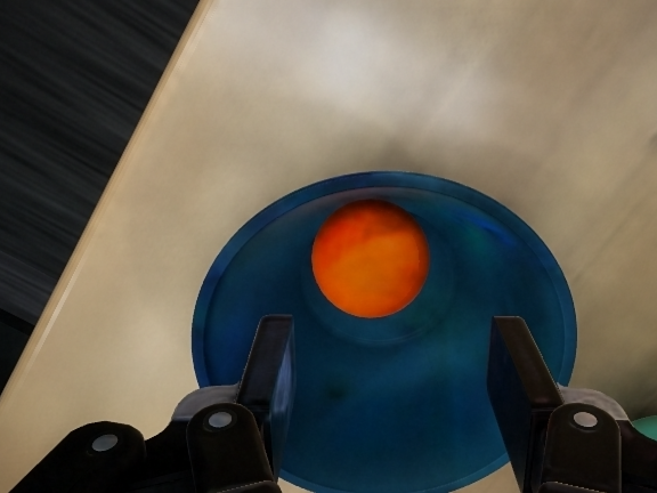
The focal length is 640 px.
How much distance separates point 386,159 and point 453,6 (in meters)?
0.057

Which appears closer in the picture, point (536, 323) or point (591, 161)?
point (536, 323)

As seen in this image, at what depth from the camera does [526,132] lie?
22.5 centimetres

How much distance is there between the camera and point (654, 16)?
8.15 inches

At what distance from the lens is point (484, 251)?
0.705 ft

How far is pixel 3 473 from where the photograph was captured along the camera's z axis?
30.0 cm

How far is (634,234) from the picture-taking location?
238 millimetres

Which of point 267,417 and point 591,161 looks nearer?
point 267,417

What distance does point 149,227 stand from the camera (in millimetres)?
247

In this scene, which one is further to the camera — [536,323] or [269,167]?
[269,167]

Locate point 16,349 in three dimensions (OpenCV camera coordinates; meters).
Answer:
(-0.692, 0.229, 1.461)

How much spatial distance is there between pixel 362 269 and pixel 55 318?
143 millimetres

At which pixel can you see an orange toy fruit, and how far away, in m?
(373,251), 0.191 m

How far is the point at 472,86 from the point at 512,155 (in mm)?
30

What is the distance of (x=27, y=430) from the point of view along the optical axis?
289 mm

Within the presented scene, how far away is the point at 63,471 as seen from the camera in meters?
0.103

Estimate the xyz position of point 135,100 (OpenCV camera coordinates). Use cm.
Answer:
(-37.2, -28.1, 125.5)

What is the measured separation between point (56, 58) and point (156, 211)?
113.4 centimetres
